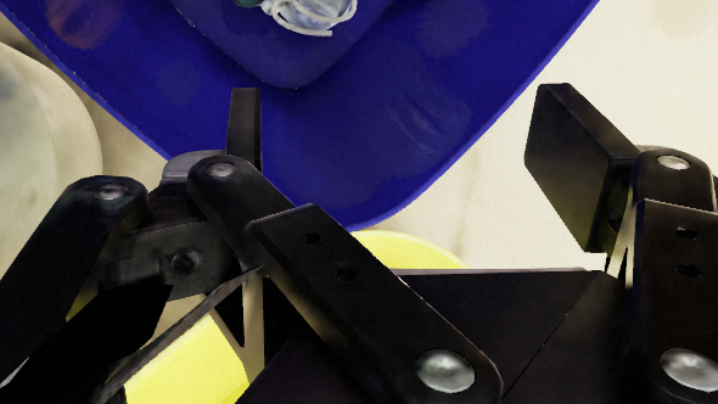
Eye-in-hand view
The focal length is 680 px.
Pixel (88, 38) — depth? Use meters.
0.22
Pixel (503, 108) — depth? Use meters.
0.22
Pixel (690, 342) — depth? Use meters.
0.08
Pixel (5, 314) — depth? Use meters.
0.08
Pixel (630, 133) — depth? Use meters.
0.33
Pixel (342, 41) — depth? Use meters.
0.29
